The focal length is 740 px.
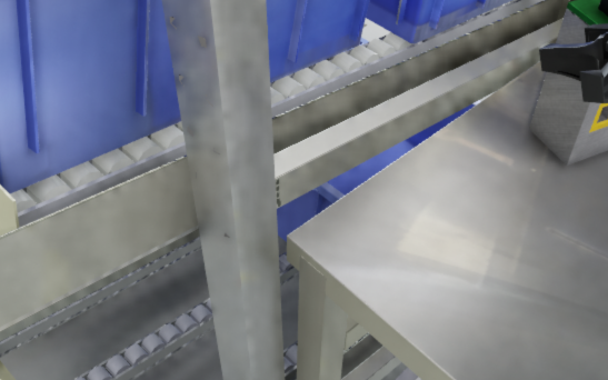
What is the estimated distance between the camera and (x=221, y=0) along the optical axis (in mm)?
472

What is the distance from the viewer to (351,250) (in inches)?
27.06

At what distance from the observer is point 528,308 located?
0.65 m

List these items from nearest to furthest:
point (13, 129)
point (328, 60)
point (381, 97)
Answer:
1. point (13, 129)
2. point (381, 97)
3. point (328, 60)

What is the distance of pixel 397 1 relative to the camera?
34.30 inches

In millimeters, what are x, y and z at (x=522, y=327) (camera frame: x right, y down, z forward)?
(189, 119, 631)

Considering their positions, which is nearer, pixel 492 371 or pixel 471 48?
pixel 492 371

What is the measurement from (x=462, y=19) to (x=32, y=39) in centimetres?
57.2

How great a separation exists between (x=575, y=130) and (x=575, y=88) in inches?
1.80

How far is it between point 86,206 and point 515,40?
59.7cm

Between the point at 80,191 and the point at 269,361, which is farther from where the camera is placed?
the point at 269,361

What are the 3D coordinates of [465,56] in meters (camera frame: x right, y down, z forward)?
(0.196, -0.163, 0.883)

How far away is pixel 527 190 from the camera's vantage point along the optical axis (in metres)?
0.75

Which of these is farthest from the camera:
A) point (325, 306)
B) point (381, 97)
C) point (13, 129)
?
point (381, 97)

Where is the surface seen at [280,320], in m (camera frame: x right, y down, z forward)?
(-0.024, 0.135, 0.767)

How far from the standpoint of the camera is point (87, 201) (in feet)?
1.85

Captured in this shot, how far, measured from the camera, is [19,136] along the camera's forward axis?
1.906ft

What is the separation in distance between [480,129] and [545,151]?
0.07 meters

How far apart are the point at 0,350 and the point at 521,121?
83.8 cm

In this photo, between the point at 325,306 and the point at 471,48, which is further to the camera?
the point at 471,48

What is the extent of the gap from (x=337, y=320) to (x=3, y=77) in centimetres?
38.8

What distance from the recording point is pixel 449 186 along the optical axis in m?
0.75

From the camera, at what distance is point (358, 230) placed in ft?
2.31
